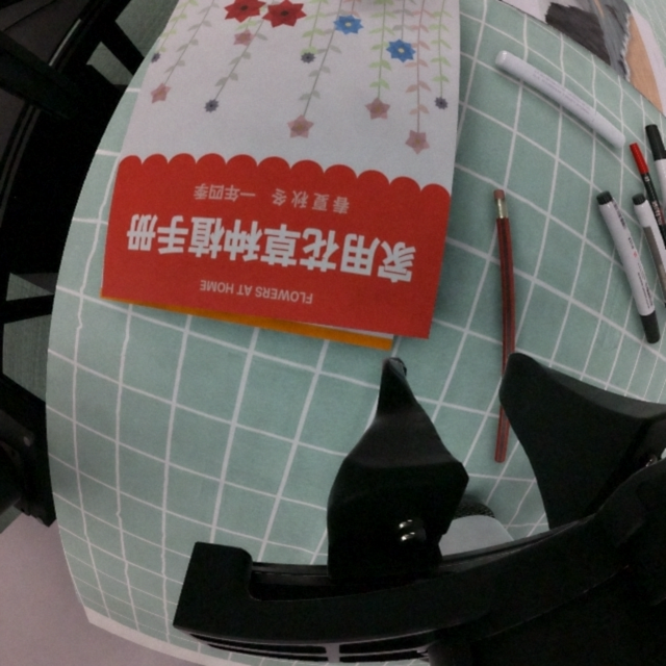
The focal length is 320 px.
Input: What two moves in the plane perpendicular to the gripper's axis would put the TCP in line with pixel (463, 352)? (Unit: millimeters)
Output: You'd move 34 millimetres right and 27 millimetres down.
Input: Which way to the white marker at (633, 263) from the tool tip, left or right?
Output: Right, judging by the image.
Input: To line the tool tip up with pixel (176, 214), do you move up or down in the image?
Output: Up.
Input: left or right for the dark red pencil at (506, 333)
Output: Looks like right.
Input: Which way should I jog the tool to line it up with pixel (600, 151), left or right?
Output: From what I can see, right.
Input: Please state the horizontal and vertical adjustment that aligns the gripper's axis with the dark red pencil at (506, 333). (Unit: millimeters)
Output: Move 61 millimetres right and 14 millimetres down.
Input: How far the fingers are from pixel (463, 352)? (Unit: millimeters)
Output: Looks like 76 millimetres.
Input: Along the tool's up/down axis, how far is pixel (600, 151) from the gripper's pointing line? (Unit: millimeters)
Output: Moving 124 millimetres up aligns it.
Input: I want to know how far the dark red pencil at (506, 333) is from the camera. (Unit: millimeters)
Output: 180 millimetres.
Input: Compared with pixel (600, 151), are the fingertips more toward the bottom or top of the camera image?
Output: The fingertips are nearer the bottom of the camera image than pixel (600, 151).
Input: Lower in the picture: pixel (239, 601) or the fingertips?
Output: Pixel (239, 601) is lower in the picture.
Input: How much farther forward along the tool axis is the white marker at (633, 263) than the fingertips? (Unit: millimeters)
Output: The white marker at (633, 263): 76 millimetres.
